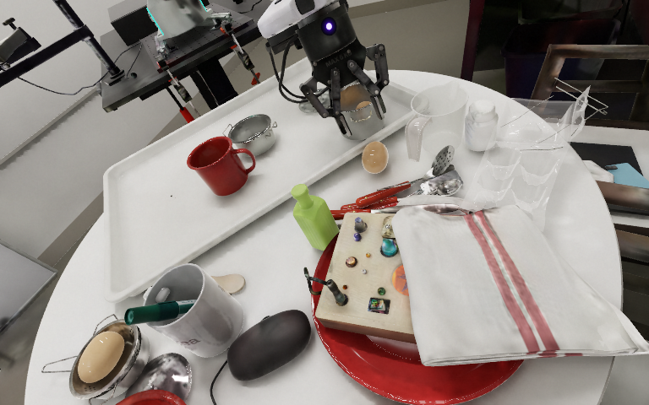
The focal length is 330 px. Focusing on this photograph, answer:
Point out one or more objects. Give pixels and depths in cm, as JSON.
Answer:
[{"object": "ladle", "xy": [444, 187], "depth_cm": 48.1}, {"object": "black computer mouse", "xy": [295, 332], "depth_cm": 38.0}, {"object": "clear measuring cup", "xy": [427, 127], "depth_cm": 50.1}, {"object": "white towel", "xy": [506, 294], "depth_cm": 30.2}, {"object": "egg", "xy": [370, 153], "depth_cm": 53.0}]

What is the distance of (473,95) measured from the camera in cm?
62.0

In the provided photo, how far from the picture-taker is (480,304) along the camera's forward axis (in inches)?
11.74

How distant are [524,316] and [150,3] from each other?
112.1 cm

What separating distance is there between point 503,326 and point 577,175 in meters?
0.281

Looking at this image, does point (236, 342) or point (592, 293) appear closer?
point (592, 293)

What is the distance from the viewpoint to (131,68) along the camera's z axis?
3.354ft

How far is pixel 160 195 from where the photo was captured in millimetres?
705

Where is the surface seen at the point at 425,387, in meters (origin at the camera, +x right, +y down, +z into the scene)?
(0.099, 0.181, 0.319)

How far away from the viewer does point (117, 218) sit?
67.8cm

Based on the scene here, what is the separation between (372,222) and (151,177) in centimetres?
58.5

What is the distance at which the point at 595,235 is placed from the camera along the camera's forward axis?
381 millimetres

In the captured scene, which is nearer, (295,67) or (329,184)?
(329,184)

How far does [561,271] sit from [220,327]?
379 millimetres

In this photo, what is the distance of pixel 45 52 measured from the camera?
854mm

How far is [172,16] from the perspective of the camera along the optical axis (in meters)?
0.924

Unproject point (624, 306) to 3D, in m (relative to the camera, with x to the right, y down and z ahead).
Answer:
(0.869, 0.303, 0.947)

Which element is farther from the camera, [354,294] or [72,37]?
[72,37]
